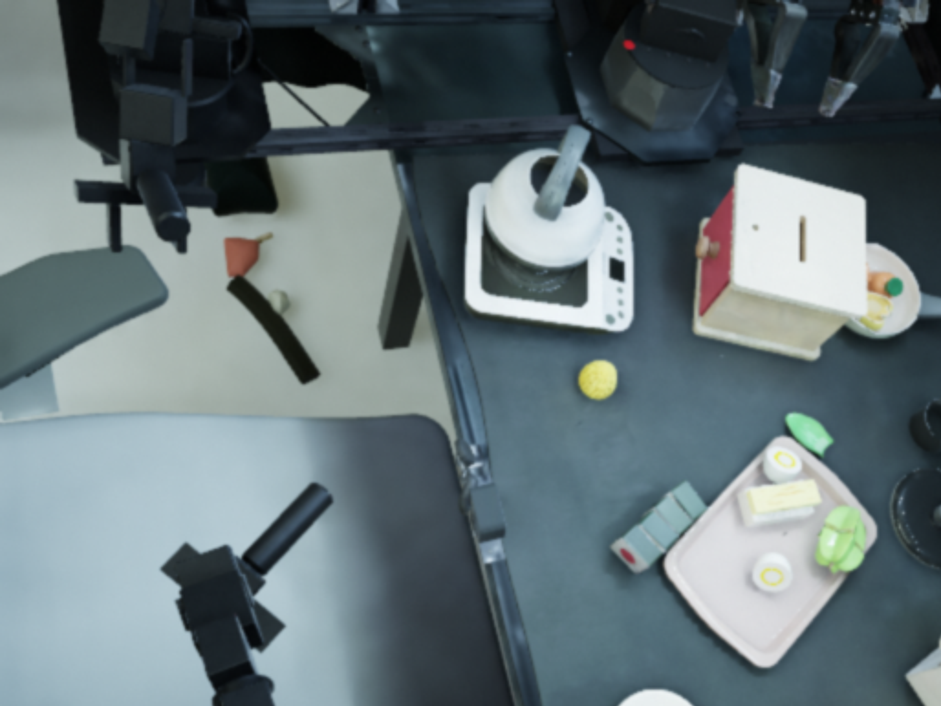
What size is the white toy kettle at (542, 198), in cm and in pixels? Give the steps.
Physical size ≈ 12.1 cm
Edges: (532, 150), (557, 270)
Size in the image = sqrt((557 - 532)^2 + (270 - 150)^2) = 123 px
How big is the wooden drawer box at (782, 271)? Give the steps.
Physical size ≈ 18.4 cm
Edges: (765, 348), (803, 179)
Size in the image = sqrt((803 - 765)^2 + (348 - 179)^2) = 173 px
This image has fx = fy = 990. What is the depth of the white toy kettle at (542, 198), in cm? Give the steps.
Distance = focal length * physical size / size in the image = 990 * 12.1 / 123 = 97.4 cm
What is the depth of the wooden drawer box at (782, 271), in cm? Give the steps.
Distance = focal length * physical size / size in the image = 990 * 18.4 / 173 = 105.3 cm
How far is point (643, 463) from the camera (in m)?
1.009
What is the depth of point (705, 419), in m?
1.048
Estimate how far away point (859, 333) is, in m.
1.130
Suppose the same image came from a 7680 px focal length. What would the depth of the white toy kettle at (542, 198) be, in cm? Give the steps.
Distance = focal length * physical size / size in the image = 7680 * 12.1 / 123 = 755.5 cm
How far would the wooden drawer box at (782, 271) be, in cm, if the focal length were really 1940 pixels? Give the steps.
Distance = focal length * physical size / size in the image = 1940 * 18.4 / 173 = 206.3 cm
